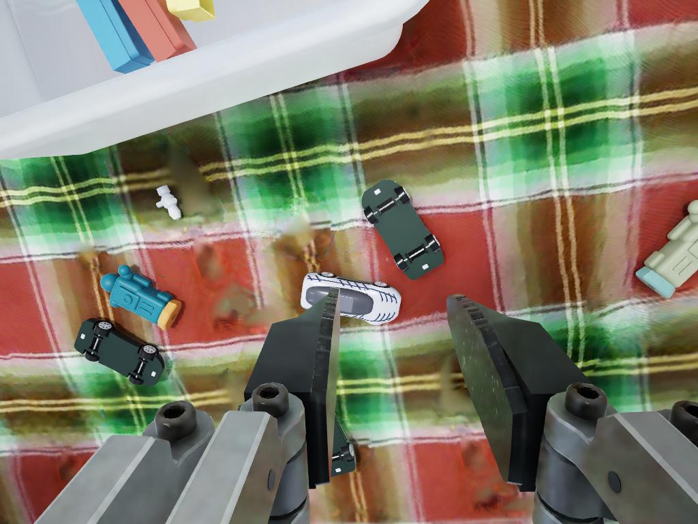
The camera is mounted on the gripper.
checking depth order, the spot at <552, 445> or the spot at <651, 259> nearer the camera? Of the spot at <651, 259> and the spot at <552, 445>, the one nearer the lens is the spot at <552, 445>.
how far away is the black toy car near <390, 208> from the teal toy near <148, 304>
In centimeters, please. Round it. From the teal toy near <148, 304> to the black toy car near <390, 208> it is 17cm.
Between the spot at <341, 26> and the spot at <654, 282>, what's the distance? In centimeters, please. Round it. A straight line from the spot at <341, 26> to the spot at <654, 282> would be 23cm long.
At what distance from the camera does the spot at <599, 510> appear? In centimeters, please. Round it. The spot at <599, 510> has a depth from the camera of 7cm.
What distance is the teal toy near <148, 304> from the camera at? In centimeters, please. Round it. The depth of the teal toy near <148, 304> is 30cm.
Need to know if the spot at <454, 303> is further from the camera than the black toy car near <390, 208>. Nope
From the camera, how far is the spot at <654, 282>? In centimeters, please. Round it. The spot at <654, 282> lies at roughly 26cm from the camera.
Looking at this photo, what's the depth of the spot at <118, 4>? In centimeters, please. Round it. Seen from the camera, the spot at <118, 4> lies at a depth of 26cm.
